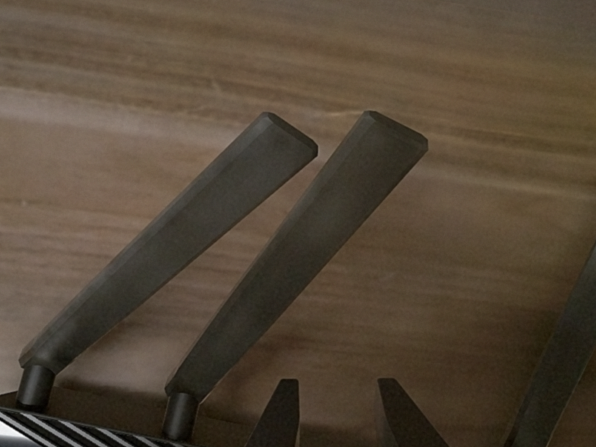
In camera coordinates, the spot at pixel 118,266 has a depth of 181 millimetres.
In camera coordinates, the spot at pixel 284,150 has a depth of 147 millimetres.
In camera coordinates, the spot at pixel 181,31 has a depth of 275 millimetres.
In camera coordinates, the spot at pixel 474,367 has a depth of 272 millimetres.
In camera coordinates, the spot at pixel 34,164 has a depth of 258 millimetres.
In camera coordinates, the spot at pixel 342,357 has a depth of 265 millimetres.
